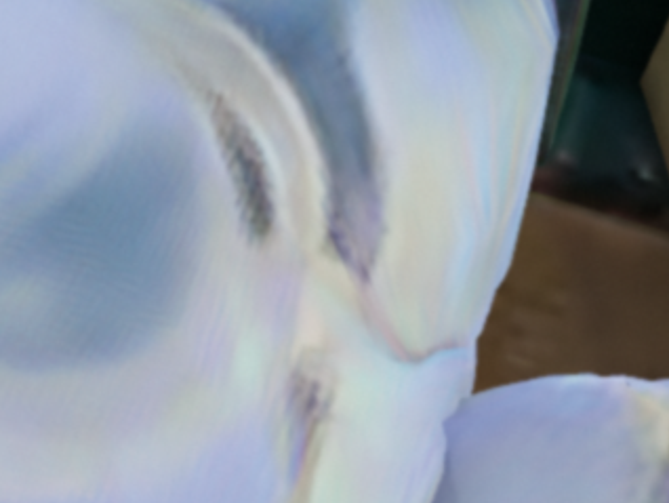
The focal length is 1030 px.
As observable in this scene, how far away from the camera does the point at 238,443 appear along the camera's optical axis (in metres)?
0.215

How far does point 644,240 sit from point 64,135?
0.264 meters

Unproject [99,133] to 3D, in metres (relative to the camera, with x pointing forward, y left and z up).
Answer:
(0.233, 0.050, 0.026)

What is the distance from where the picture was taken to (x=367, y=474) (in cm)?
19.3

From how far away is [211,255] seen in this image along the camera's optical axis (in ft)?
0.795

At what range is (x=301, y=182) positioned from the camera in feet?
0.808

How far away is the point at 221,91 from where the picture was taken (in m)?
0.252

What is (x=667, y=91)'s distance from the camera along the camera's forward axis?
0.398 m

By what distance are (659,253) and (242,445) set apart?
0.838 feet

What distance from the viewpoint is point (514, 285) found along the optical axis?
0.418 meters

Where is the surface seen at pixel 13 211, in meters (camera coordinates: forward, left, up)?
(0.242, 0.071, 0.009)

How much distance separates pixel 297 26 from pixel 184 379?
0.285 feet

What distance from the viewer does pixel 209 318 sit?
23.5 centimetres

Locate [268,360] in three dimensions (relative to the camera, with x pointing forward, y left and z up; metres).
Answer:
(0.225, 0.014, -0.023)

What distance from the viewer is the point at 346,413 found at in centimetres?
20.3

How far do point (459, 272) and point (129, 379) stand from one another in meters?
0.082
